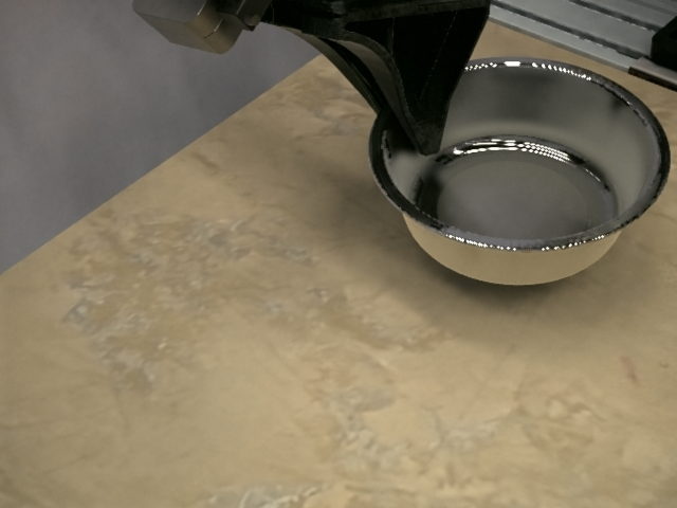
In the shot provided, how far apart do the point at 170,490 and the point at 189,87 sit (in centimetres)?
28.6

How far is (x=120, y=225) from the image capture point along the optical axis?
585mm

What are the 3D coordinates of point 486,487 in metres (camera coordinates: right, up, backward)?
(0.060, -0.094, -0.446)

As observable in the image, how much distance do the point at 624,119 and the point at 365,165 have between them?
0.146m

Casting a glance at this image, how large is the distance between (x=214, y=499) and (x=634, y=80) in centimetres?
34.7

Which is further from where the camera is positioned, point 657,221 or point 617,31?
point 617,31

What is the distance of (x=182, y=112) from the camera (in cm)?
66.9

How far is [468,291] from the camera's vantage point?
1.725ft

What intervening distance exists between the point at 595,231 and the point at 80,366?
242mm

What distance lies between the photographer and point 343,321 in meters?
0.520

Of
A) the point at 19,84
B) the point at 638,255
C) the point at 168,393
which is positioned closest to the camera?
the point at 168,393

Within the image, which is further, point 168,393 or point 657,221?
point 657,221

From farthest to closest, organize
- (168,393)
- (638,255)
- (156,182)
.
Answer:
(156,182), (638,255), (168,393)

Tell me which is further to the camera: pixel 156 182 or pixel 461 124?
pixel 156 182

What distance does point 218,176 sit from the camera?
23.90 inches

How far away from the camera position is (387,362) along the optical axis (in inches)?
19.64

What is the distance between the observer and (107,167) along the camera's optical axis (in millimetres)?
642

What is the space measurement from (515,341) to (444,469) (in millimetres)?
77

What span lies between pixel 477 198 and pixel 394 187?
6.7cm

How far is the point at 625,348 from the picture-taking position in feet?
1.611

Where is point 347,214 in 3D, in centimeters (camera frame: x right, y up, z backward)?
(0.5, 2.1, -57.4)

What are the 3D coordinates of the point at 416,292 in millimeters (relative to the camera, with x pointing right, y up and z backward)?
(37, -19, -529)

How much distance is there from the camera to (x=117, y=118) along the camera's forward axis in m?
0.631
